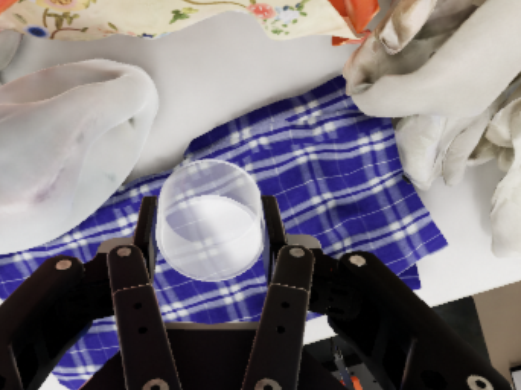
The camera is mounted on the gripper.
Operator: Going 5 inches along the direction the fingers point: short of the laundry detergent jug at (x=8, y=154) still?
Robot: Nope
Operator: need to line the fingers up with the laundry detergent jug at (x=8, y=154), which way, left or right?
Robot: left
